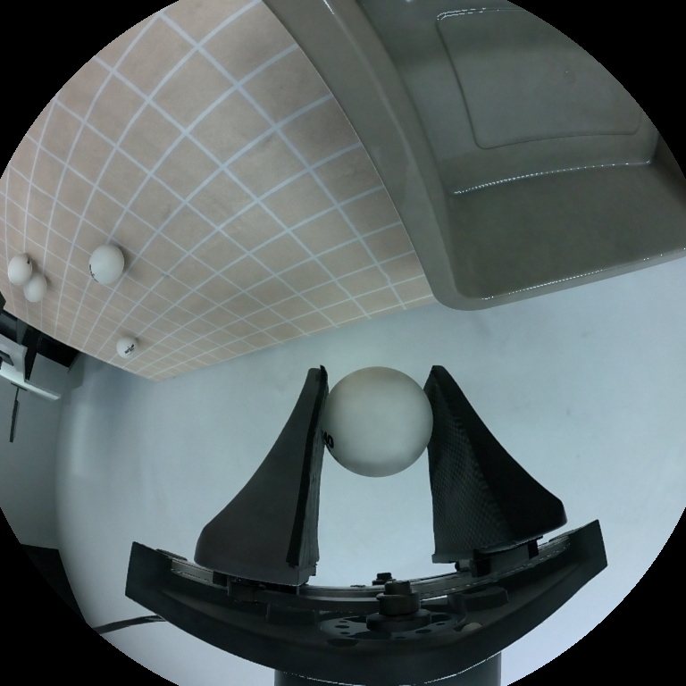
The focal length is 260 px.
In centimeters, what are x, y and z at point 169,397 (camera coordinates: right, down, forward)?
(-41.0, 12.8, 51.6)

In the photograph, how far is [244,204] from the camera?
0.174 m

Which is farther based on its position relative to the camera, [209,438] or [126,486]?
[126,486]

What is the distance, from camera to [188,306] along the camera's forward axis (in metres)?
0.293

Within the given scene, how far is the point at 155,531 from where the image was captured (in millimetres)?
386

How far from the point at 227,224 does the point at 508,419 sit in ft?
1.062

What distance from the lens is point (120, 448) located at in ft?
1.927

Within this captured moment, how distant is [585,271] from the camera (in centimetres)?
11.6

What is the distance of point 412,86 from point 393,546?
0.390m

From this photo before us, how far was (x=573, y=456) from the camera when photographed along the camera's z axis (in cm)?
17.4

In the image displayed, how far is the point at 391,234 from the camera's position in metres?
0.213

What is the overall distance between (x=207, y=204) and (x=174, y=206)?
0.031m

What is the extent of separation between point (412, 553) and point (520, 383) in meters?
0.215

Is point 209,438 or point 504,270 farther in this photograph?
point 209,438

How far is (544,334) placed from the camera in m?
0.235

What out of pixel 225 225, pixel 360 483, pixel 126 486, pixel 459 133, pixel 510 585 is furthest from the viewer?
pixel 126 486

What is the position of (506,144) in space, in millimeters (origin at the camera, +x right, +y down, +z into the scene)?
(114, -138, 119)
